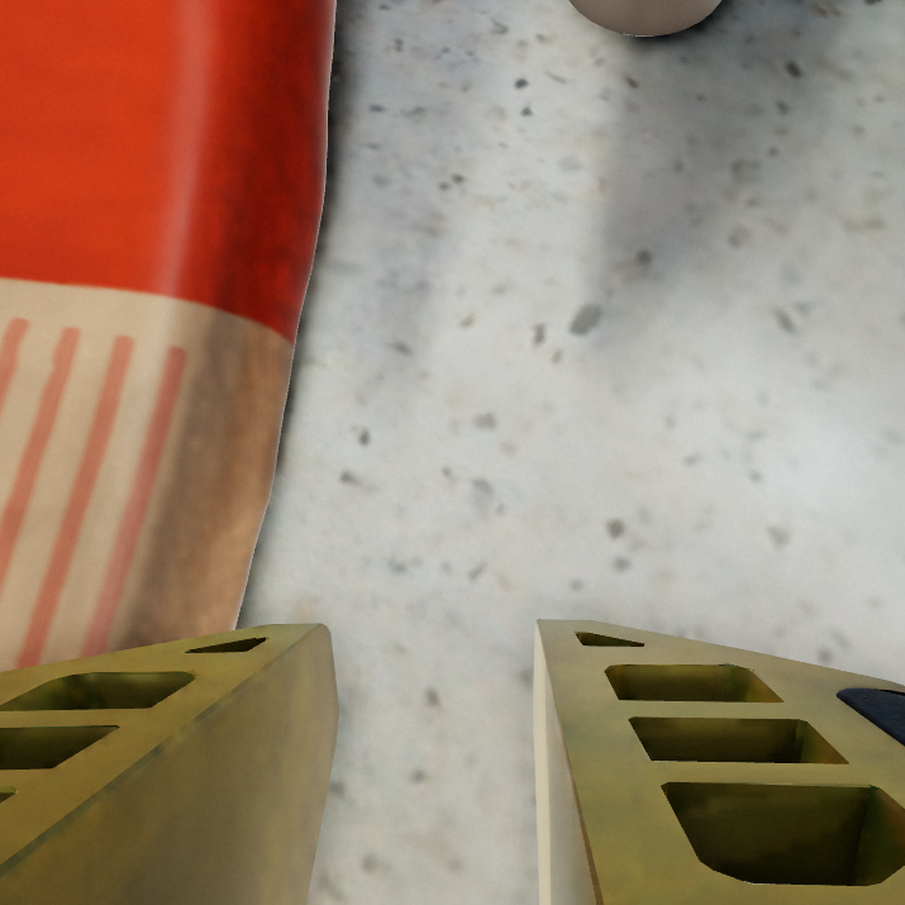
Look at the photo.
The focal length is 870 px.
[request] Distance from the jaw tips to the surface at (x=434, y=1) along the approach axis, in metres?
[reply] 0.081 metres
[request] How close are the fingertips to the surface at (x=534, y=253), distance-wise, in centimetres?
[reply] 6.2 centimetres
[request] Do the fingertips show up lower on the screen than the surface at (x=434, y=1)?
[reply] yes
